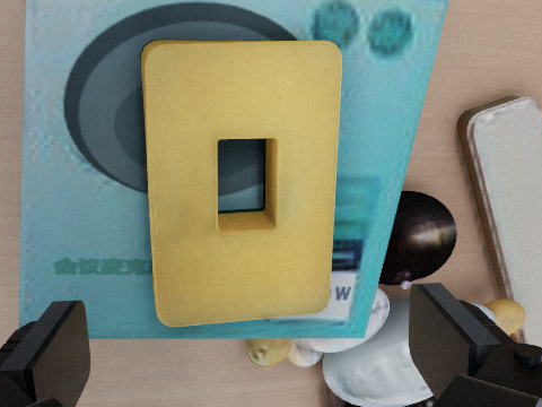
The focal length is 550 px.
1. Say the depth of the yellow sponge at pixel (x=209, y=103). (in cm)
Roughly 18.0 cm
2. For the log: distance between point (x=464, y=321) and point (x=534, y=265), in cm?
Roughly 26.6 cm
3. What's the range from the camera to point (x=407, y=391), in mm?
Roughly 308 mm
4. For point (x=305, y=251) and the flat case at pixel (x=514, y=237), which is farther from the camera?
The flat case at pixel (x=514, y=237)
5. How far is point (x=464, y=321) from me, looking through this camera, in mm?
Roughly 121 mm
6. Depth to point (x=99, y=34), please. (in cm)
Roughly 18.8 cm
